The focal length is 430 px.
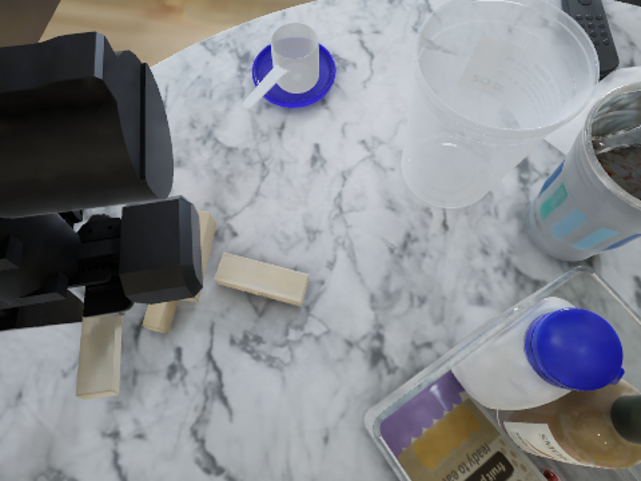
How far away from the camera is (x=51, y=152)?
0.463 feet

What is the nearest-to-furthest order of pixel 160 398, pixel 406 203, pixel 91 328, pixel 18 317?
pixel 18 317 < pixel 91 328 < pixel 160 398 < pixel 406 203

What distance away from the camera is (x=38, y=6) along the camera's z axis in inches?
57.83

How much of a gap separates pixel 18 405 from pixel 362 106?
1.307 ft

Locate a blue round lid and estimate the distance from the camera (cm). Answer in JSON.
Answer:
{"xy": [327, 80], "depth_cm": 44.2}

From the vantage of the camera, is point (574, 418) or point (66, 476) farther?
point (66, 476)

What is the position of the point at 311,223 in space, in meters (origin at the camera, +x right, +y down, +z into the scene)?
(-0.008, -0.015, 0.387)

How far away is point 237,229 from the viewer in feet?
1.266

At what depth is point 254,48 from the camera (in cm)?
46.1

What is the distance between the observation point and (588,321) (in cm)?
21.1

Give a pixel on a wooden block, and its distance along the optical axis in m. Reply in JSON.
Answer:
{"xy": [106, 380], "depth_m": 0.293}

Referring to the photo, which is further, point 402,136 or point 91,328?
point 402,136

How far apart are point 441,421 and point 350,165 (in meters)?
0.231

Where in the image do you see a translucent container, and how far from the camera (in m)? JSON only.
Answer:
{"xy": [462, 143], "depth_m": 0.287}

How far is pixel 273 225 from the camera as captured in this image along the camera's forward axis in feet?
1.270

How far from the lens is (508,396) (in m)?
0.241

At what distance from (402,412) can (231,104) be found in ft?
1.065

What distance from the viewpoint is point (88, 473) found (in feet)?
1.036

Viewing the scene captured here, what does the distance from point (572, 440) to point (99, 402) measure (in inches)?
12.74

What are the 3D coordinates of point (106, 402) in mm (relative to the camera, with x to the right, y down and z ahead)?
(-168, 127, 333)
